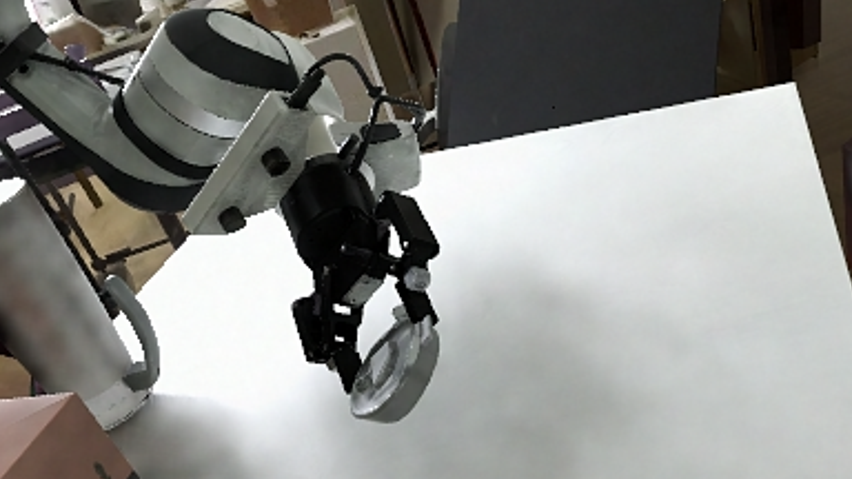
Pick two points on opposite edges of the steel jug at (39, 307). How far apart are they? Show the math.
Physical size ≈ 9.0 cm
Opposite edges: (2, 341), (81, 270)
Apparent size = √((81 − 2)² + (341 − 270)²) = 106 px
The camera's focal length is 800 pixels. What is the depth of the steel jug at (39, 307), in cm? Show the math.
Depth = focal length × physical size ÷ apparent size = 800 × 9.0 ÷ 106 = 67.9 cm
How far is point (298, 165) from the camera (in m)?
0.619
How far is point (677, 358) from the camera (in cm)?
61.2
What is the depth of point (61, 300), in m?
0.705
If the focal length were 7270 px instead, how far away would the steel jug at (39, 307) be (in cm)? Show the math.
Depth = focal length × physical size ÷ apparent size = 7270 × 9.0 ÷ 106 = 617.3 cm
